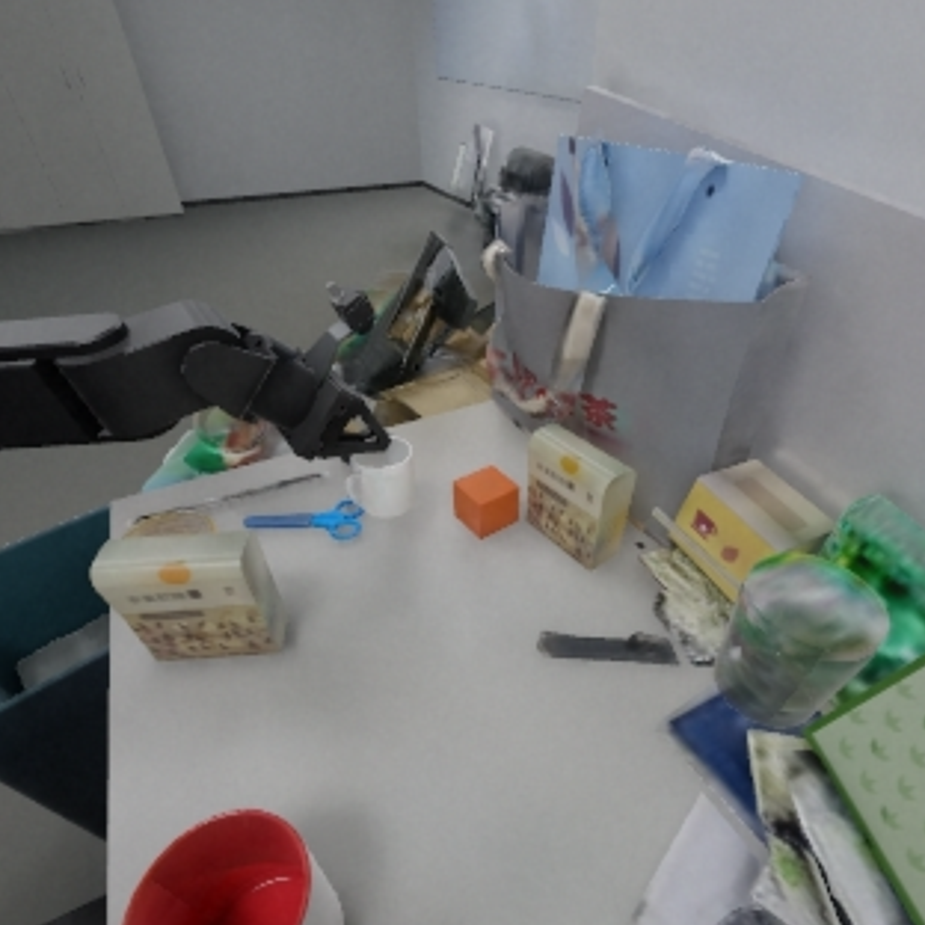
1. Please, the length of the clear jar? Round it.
13 centimeters.
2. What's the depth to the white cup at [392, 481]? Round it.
50 centimeters.
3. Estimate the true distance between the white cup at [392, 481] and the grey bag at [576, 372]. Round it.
19 centimeters.
